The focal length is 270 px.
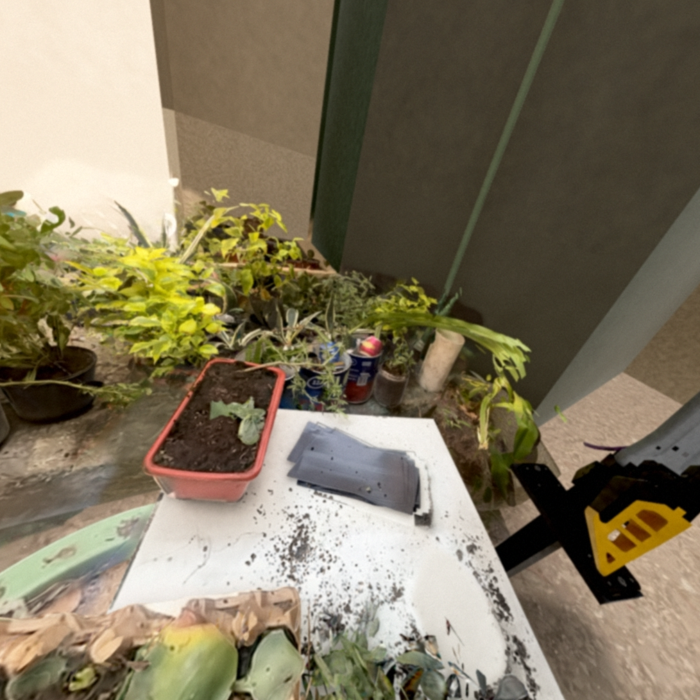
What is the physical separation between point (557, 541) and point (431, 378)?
614 mm

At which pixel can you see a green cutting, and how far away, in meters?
[253,427], 0.369 meters

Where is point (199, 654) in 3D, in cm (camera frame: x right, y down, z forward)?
(-11.5, 23.2, 20.5)

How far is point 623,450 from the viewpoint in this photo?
0.40m

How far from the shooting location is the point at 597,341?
95.0 centimetres

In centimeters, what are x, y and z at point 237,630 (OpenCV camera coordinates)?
(-9.5, 23.5, 22.6)

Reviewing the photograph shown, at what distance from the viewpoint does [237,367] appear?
0.46 meters

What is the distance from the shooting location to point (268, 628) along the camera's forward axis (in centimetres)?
23.9

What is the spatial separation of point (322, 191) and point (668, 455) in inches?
69.45

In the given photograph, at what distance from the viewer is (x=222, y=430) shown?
0.36 metres

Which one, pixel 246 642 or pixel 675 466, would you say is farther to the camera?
pixel 675 466

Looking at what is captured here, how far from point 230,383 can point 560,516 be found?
1.924 feet

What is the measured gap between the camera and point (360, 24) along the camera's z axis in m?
1.11

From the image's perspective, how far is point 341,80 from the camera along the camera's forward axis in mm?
1309

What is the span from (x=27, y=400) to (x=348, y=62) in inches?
67.39

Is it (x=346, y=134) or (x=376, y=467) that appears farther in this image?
(x=346, y=134)

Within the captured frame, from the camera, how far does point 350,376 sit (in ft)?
2.84

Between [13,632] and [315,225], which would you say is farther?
[315,225]
